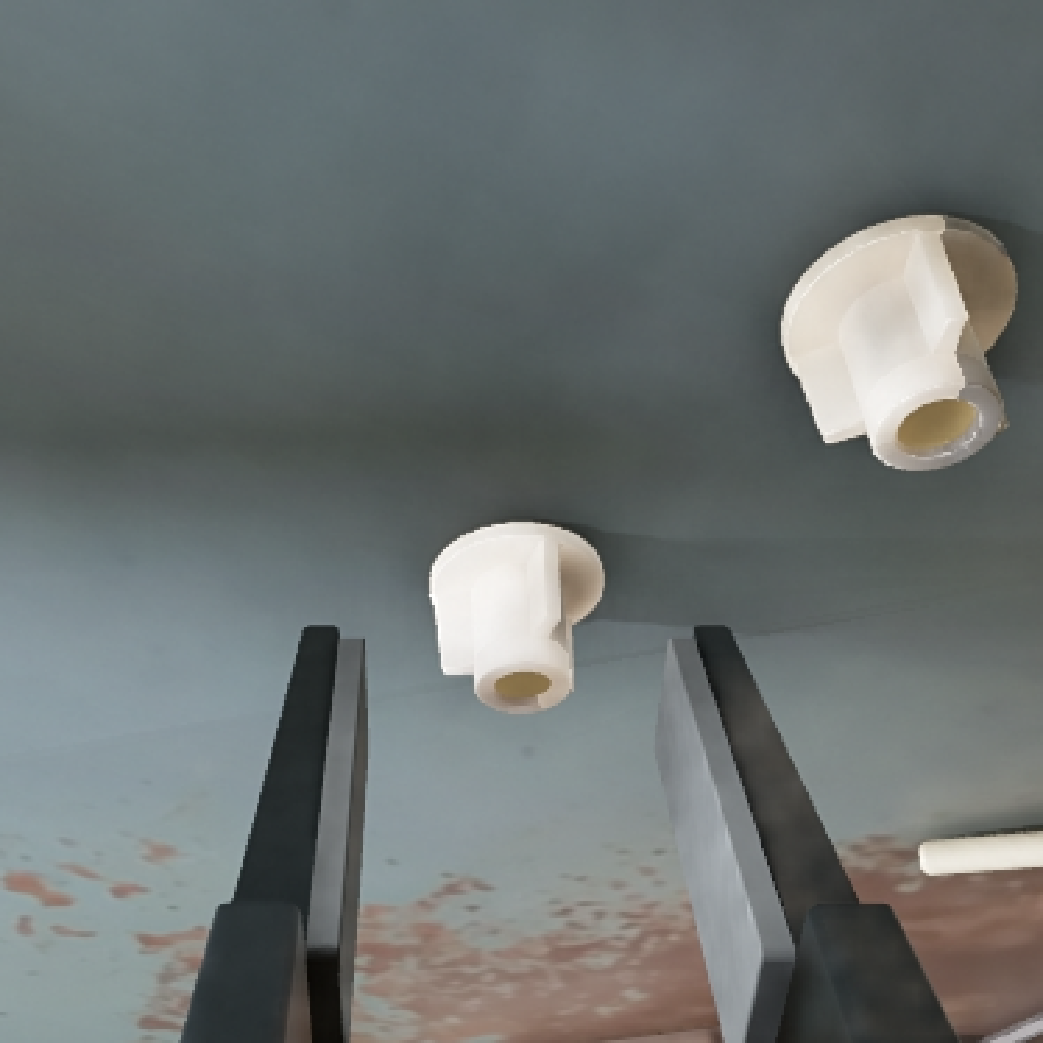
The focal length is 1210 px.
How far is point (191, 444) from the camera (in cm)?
14.8
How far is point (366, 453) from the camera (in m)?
0.149
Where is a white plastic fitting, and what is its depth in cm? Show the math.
Pixel: (503, 612)
Edges: (482, 699), (533, 524)
Apparent size = sqrt((533 - 482)^2 + (699 - 524)^2) = 182 px
Actual size ≈ 2.4 cm
Distance from the camera = focal length * actual size / apparent size = 1210 * 2.4 / 182 = 16.0 cm
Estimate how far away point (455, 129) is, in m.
0.114
